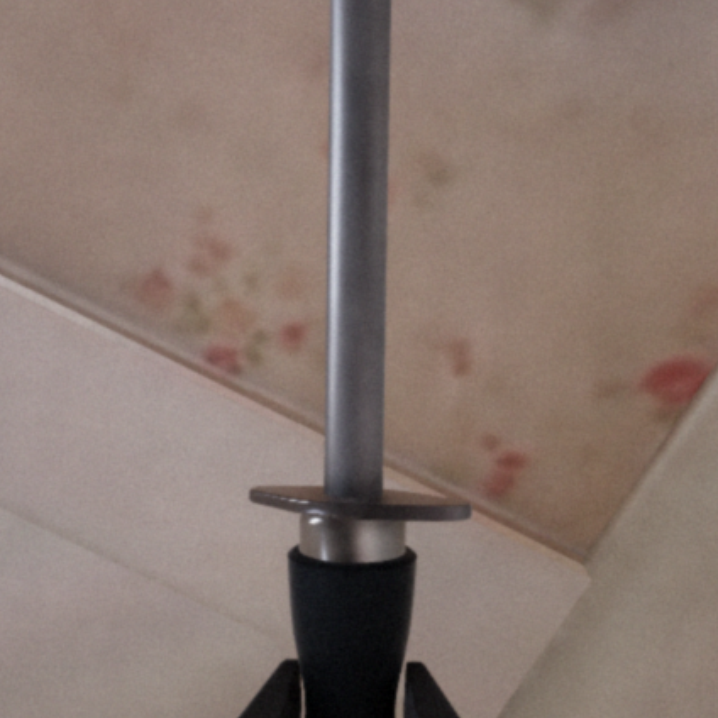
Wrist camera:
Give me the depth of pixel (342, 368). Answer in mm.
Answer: about 89 mm
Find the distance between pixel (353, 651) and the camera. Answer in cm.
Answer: about 7.7 cm
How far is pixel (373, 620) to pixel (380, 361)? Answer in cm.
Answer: about 4.2 cm
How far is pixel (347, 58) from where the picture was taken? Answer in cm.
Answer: about 9.5 cm
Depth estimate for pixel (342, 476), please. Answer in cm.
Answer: about 8.7 cm
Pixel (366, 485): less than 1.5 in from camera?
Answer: no
